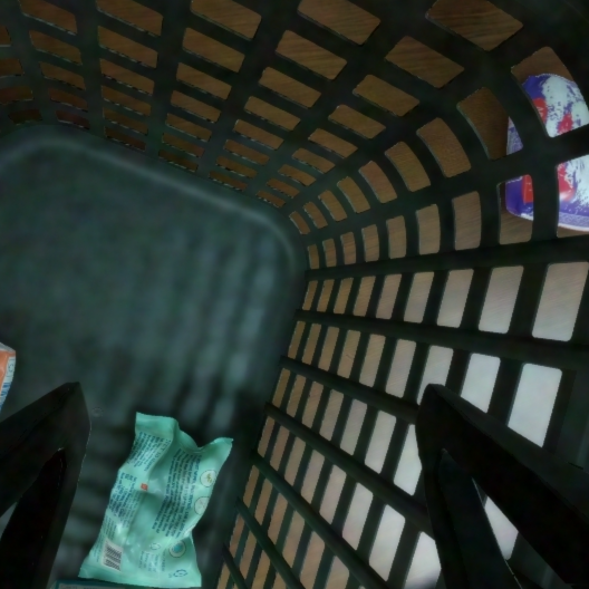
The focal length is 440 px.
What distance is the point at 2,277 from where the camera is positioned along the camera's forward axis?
0.272 m

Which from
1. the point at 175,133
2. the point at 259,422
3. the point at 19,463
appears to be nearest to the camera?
the point at 19,463

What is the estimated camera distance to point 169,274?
31.1cm

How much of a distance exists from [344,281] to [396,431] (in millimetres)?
202

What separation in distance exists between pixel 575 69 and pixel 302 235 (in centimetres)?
19.7

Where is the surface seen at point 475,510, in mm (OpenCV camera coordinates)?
(36, 44, 91)

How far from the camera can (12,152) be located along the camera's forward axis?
0.273 m

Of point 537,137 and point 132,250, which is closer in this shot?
point 537,137

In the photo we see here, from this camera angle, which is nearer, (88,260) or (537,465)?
(537,465)

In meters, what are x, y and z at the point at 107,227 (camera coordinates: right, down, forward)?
(-0.130, -0.046, 0.296)

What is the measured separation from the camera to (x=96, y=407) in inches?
11.47

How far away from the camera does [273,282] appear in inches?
13.33

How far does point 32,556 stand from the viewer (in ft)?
0.257

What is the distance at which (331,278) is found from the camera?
296 mm

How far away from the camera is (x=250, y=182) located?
0.293 meters

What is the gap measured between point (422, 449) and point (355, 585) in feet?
0.411

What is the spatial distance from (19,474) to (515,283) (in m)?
0.469

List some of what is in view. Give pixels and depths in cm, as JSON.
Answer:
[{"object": "grey plastic basket", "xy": [86, 259], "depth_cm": 29.1}]
